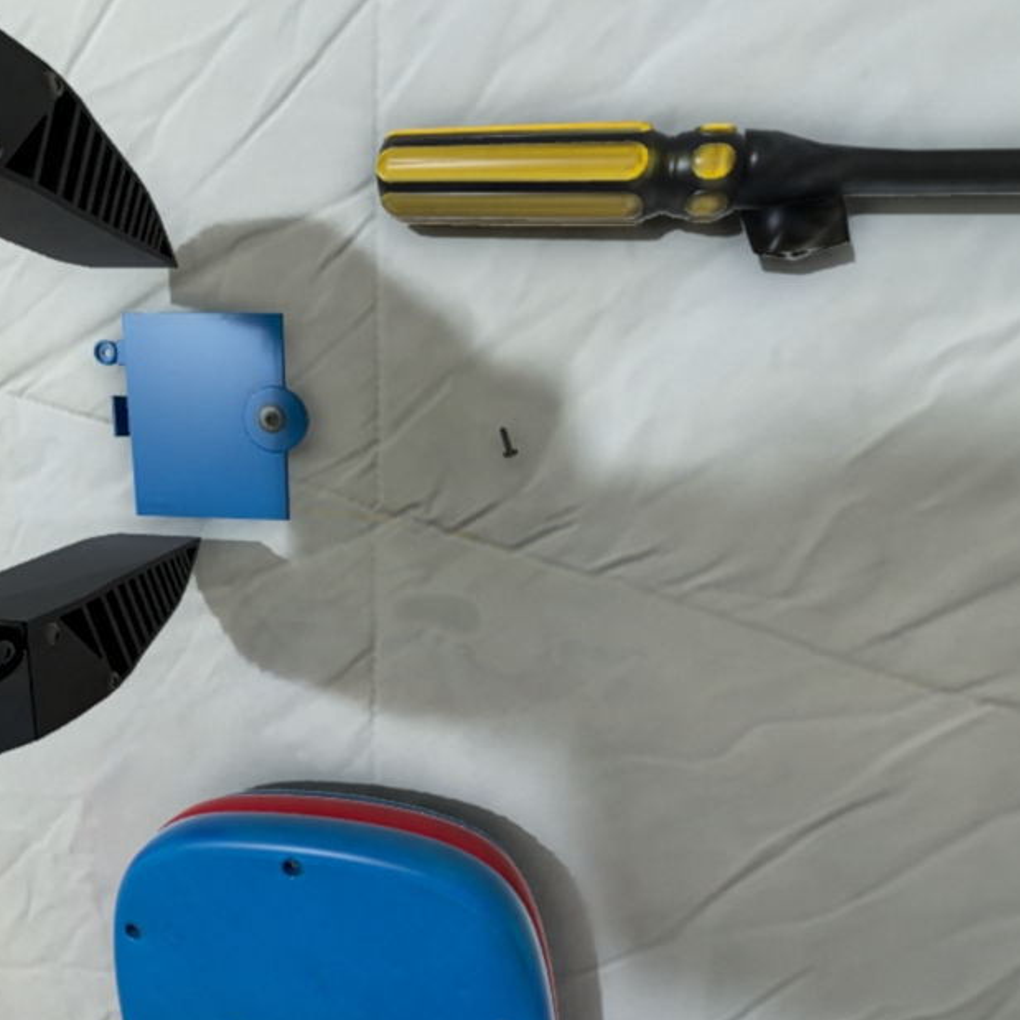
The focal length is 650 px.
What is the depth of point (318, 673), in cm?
18.8
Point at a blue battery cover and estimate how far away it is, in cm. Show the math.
Position in the image: (213, 391)
Edges: (201, 313), (201, 517)
Apparent size = 517 - 313 = 204 px
Physical size ~ 5.5 cm
Distance from the camera = focal length * physical size / apparent size = 650 * 5.5 / 204 = 17.5 cm
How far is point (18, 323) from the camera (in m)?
0.194
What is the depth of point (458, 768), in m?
0.183
